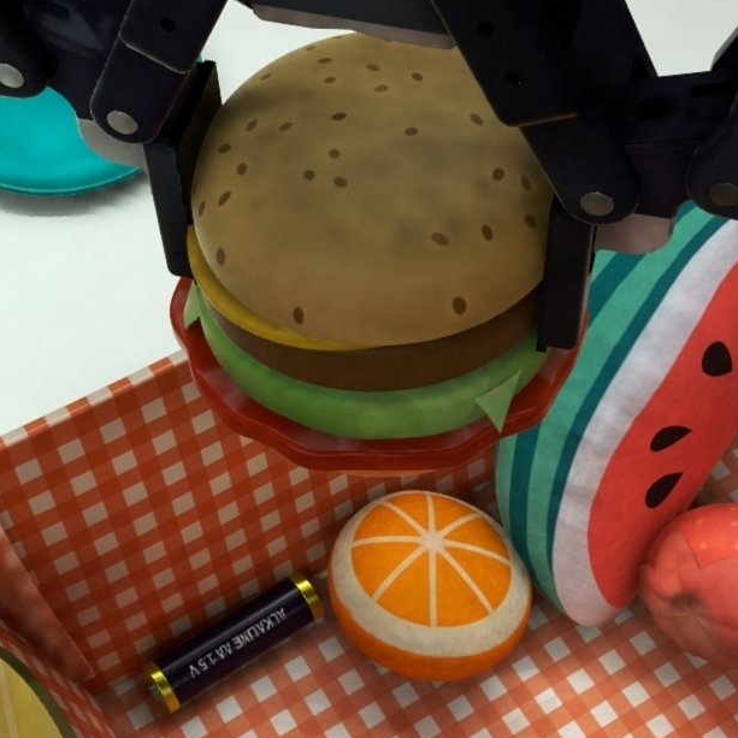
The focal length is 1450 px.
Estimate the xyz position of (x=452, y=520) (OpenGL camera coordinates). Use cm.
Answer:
(2.2, -3.9, -37.7)

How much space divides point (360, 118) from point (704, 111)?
5.6 cm

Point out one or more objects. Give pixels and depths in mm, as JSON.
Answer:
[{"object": "orange slice plush", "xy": [446, 577], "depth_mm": 366}, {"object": "battery", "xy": [283, 603], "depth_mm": 391}, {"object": "strawberry plush", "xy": [691, 592], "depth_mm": 364}]

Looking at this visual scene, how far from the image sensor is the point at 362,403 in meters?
0.250

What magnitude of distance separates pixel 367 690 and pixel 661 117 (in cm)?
21.8

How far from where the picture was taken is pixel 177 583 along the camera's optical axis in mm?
376

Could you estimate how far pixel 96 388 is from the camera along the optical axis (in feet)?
1.495

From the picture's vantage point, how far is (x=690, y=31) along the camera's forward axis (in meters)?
0.547

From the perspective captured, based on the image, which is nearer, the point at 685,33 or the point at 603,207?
the point at 603,207

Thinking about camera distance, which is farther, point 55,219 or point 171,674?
point 55,219

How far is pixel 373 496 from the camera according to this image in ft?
1.316

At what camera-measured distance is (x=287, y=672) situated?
0.393 meters

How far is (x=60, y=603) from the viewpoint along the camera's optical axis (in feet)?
1.177

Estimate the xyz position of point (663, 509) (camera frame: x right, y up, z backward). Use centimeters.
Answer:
(7.7, -3.7, -38.1)

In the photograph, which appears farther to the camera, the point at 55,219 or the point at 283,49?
the point at 283,49

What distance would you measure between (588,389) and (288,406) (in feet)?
0.403

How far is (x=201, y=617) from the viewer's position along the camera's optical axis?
39.0 centimetres
